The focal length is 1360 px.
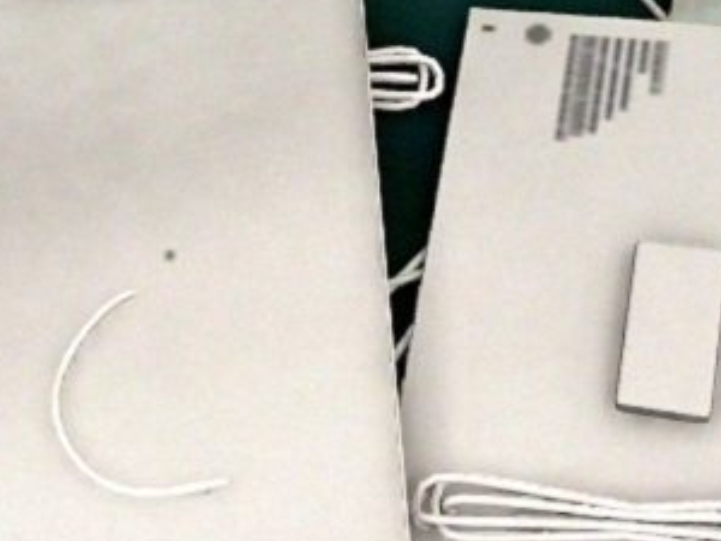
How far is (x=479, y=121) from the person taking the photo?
20.82 inches

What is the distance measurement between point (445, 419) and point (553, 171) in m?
0.102

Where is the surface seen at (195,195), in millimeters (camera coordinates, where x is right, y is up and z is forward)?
(-61, 27, 496)

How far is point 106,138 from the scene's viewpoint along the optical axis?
0.501 meters

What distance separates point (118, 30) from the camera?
20.18 inches

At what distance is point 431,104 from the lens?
1.774 feet

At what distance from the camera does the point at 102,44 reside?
511mm

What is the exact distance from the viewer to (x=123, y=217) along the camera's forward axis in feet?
1.618

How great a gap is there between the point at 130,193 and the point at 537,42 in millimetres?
169

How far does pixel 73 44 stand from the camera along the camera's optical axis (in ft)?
1.676

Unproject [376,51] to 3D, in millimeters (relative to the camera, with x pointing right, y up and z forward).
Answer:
(6, 86, 533)

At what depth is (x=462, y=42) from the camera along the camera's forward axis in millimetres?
550

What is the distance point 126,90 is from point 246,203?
0.213ft

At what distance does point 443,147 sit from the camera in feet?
1.760

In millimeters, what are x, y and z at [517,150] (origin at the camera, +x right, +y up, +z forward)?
(59, 46, 523)
